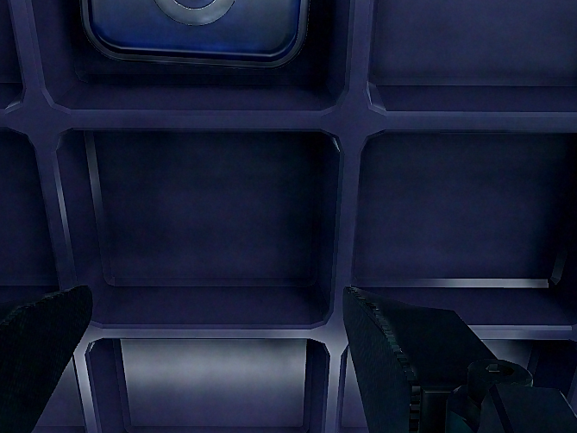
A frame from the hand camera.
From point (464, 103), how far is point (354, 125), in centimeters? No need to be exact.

Straight line: 3 cm.

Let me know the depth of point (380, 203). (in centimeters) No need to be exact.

Roughly 16 cm from the viewpoint.

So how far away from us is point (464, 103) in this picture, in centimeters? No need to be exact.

Looks like 14 cm.

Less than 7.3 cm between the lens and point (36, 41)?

Nope

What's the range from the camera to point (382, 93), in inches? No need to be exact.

The camera is 6 in from point (382, 93).

